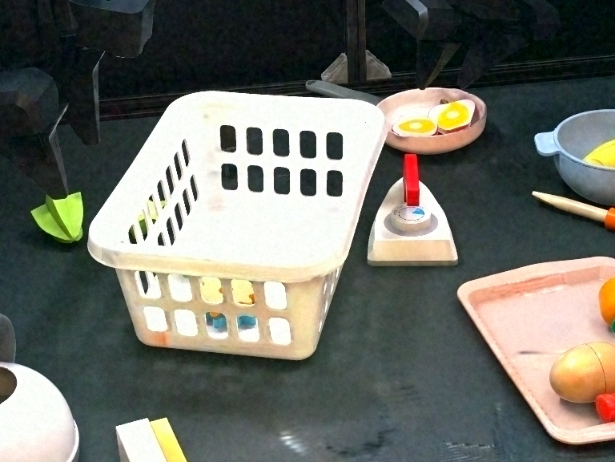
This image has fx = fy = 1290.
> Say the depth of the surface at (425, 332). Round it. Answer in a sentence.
The surface at (425, 332) sits about 41 in away.
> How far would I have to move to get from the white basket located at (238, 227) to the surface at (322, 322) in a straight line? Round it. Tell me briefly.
Just about 7 in.
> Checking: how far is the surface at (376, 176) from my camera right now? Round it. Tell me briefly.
Around 50 in.
